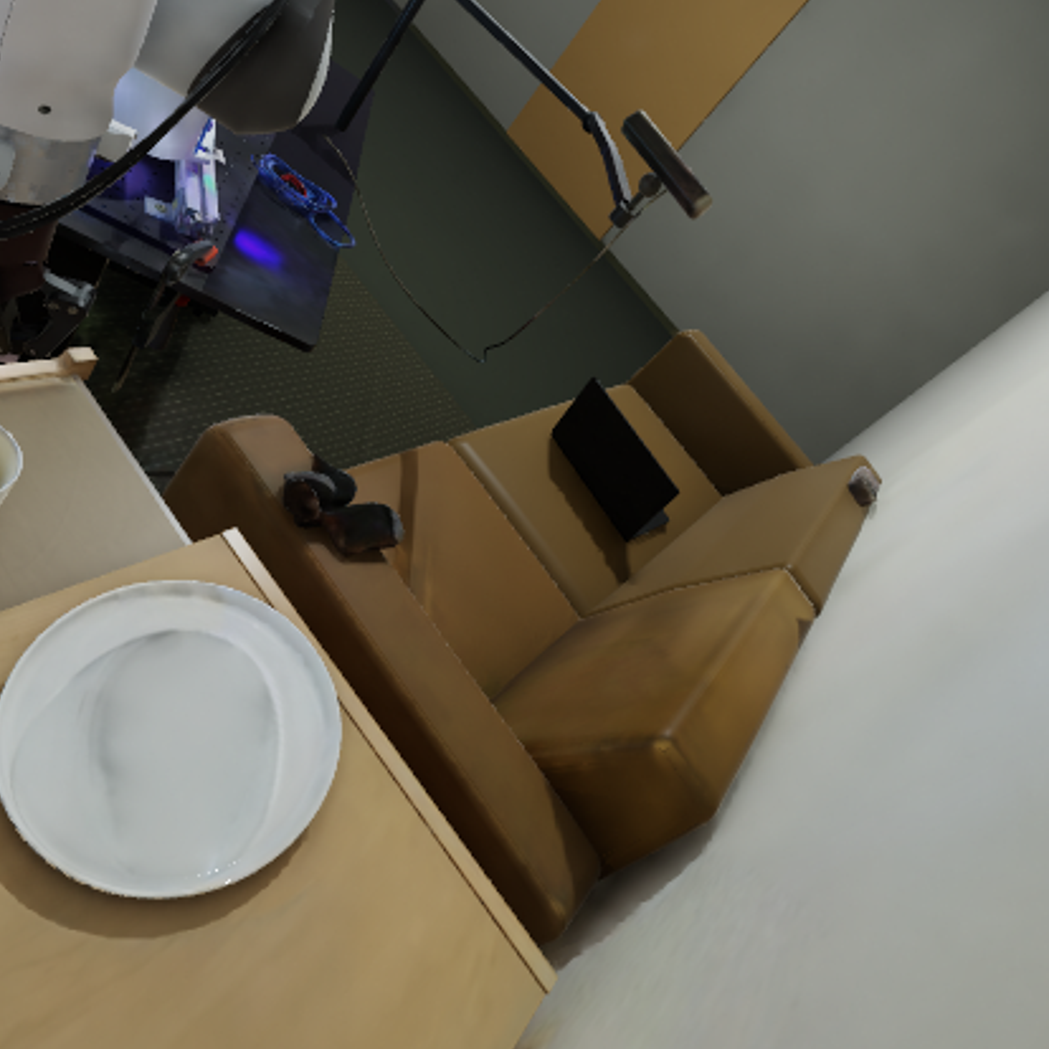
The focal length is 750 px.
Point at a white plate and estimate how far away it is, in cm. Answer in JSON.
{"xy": [138, 713], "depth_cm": 61.3}
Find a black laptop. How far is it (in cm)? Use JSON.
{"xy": [616, 482], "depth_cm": 172.0}
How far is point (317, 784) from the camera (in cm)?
66.6
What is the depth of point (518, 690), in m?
1.185
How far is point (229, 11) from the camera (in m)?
0.431
